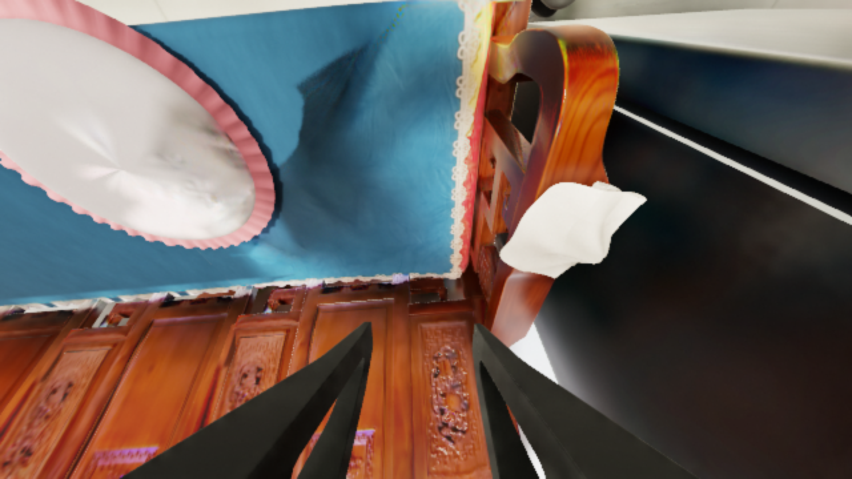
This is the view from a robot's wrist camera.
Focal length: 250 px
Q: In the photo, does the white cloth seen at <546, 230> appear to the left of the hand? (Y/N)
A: N.
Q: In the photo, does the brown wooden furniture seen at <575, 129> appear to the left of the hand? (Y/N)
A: N.
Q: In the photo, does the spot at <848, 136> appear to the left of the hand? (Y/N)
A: N.
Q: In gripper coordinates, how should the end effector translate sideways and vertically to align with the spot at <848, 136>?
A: Right: 29.3 centimetres, then up: 8.3 centimetres.
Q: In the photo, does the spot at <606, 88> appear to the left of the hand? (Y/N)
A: N.
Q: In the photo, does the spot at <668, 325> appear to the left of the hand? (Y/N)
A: N.
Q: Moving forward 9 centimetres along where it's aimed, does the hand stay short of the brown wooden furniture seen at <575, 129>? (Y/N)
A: Y.
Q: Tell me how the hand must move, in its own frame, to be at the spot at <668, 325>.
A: Right: 30.2 centimetres, then down: 13.2 centimetres, then forward: 16.1 centimetres.
